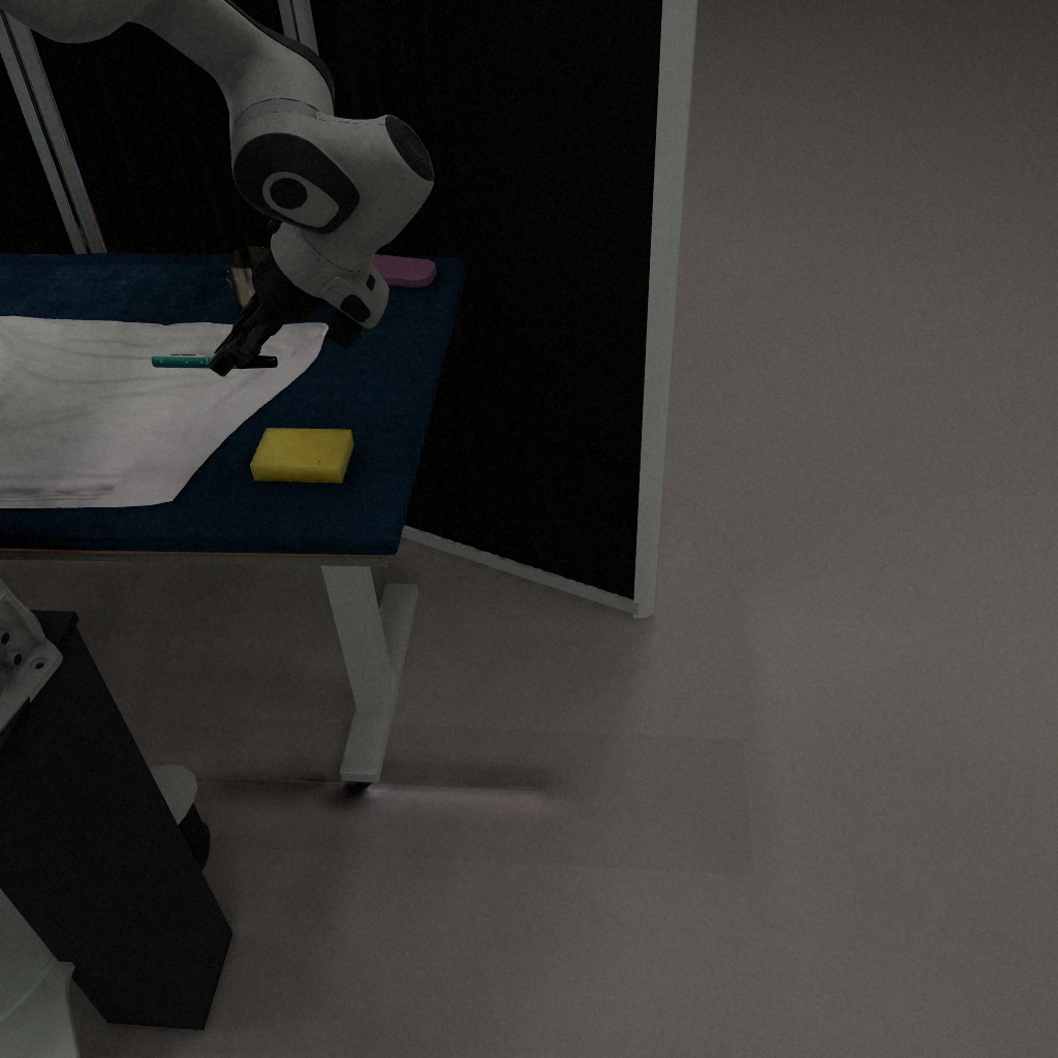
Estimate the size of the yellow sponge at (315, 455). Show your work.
True span ~ 10.7 cm
Edges: (255, 454), (350, 456)
Span in pixels = sqrt((350 - 255)**2 + (456 - 454)**2) = 95 px
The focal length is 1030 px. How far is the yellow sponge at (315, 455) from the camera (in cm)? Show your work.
Distance = focal length * true span / span in pixels = 1030 * 10.7 / 95 = 116.0 cm
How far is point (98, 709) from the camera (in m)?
1.118
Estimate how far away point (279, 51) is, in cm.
94.0
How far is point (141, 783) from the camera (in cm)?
122.4
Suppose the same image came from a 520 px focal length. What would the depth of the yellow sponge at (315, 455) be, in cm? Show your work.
Distance = focal length * true span / span in pixels = 520 * 10.7 / 95 = 58.6 cm
